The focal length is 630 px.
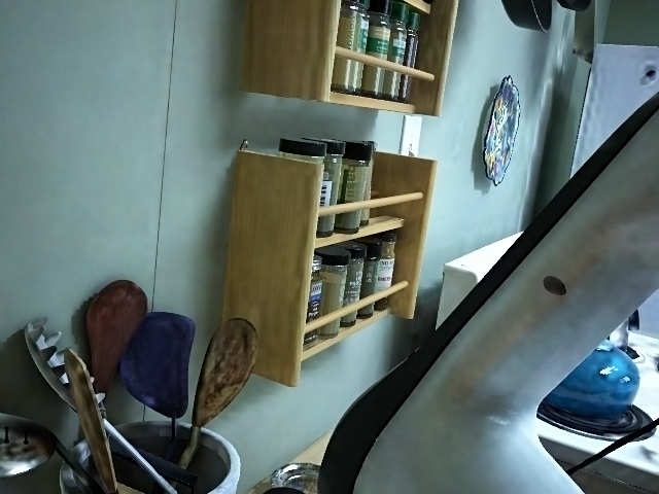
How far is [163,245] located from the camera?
58.2 centimetres

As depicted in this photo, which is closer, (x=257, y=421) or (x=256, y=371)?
(x=256, y=371)

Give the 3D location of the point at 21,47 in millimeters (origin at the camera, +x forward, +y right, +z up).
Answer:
(426, -207, 134)

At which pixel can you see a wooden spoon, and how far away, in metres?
(219, 361), 0.577 metres

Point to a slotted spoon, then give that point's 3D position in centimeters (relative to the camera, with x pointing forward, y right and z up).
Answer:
(20, 437), at (41.6, -20.3, -12.5)

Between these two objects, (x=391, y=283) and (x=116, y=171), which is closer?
(x=116, y=171)

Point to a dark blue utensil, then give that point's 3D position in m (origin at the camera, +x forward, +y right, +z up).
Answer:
(166,365), at (0.572, -0.147, -0.107)

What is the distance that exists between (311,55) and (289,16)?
0.043m

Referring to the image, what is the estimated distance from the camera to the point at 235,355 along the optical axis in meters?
0.567

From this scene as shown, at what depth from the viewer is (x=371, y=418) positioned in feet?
0.892

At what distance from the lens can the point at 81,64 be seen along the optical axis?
0.469 meters

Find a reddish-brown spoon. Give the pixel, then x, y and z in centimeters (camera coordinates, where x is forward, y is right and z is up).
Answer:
(123,316), at (55.1, -17.9, -6.0)

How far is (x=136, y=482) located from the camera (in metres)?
0.579

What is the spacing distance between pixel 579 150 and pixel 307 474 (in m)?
1.275

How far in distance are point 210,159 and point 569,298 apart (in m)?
0.437

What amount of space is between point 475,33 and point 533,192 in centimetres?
89.8

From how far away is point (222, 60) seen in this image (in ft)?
1.968

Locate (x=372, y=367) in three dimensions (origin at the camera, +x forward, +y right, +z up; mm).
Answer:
(1089, 73, -208)

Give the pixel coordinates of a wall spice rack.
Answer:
(271,213)

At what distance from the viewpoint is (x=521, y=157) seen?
171.5 centimetres

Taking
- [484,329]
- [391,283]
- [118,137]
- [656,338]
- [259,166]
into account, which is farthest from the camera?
[656,338]

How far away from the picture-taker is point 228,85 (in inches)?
24.16
